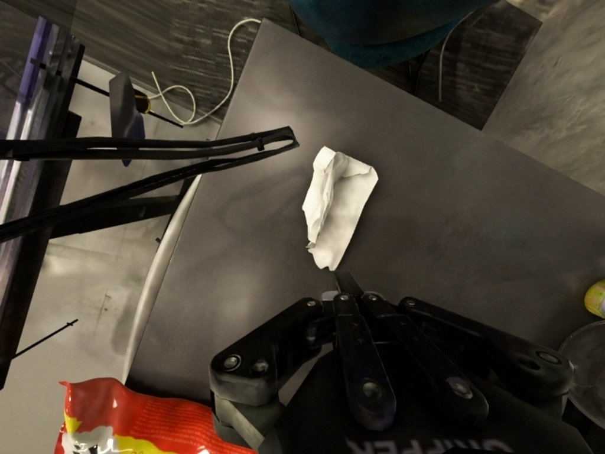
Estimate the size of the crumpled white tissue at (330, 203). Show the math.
True span: about 11.0 cm
Opposite edges: (309, 251), (351, 157)
Span in pixels = sqrt((351 - 309)^2 + (251 - 157)^2) = 103 px
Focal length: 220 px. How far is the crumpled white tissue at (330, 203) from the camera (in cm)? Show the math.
Depth = focal length * true span / span in pixels = 220 * 11.0 / 103 = 23.5 cm
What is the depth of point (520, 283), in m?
0.26
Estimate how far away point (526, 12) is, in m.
0.95
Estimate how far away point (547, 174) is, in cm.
23.8
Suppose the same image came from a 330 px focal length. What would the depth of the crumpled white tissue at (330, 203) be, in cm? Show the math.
Depth = focal length * true span / span in pixels = 330 * 11.0 / 103 = 35.2 cm
